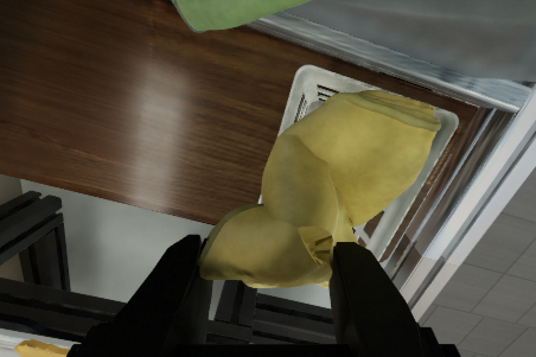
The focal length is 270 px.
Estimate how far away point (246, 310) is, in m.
0.285
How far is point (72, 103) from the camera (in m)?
0.215
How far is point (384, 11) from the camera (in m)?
0.094
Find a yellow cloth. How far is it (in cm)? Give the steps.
Pixel: (323, 197)
Edges: (245, 283), (398, 94)
Apparent size = sqrt((398 - 245)^2 + (283 - 94)^2) = 243 px
Actual size ≈ 7.5 cm
Distance from the camera = focal length * actual size / apparent size = 270 * 7.5 / 243 = 8.3 cm
